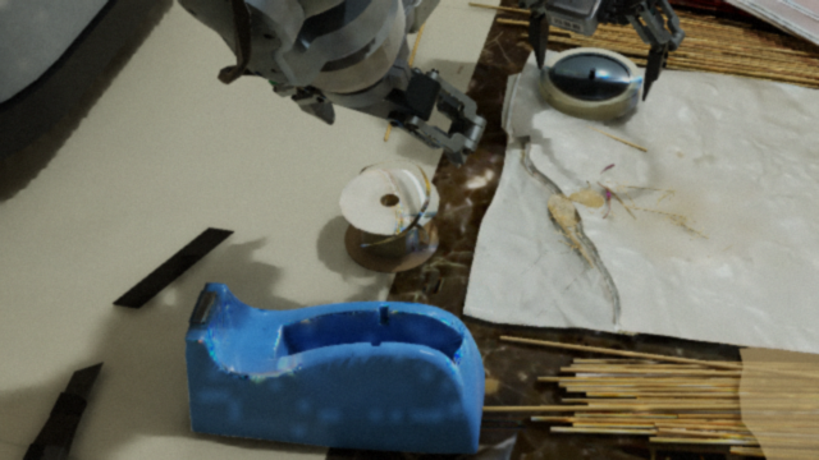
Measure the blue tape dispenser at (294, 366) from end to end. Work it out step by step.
True span ≈ 19.3 cm
Edges: (185, 355), (484, 386)
Span in the image = √((484 - 185)² + (386 - 355)²) = 301 px
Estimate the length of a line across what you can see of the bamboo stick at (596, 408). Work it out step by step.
True span ≈ 17.4 cm
Edges: (482, 409), (740, 407)
Span in the image = √((740 - 482)² + (409 - 407)²) = 258 px
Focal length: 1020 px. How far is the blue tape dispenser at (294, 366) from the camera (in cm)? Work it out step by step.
Distance from the camera = focal length × true span / span in the image = 1020 × 19.3 / 301 = 65.4 cm
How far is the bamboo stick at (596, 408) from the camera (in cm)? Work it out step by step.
Distance from the camera = focal length × true span / span in the image = 1020 × 17.4 / 258 = 68.8 cm
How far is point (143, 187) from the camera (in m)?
0.878
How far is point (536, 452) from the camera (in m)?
0.683
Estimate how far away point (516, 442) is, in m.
0.688
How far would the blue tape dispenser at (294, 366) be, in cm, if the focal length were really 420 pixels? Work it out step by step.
Distance from the camera = focal length × true span / span in the image = 420 × 19.3 / 301 = 26.9 cm
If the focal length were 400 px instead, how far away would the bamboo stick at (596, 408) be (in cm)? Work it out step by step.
Distance from the camera = focal length × true span / span in the image = 400 × 17.4 / 258 = 27.0 cm
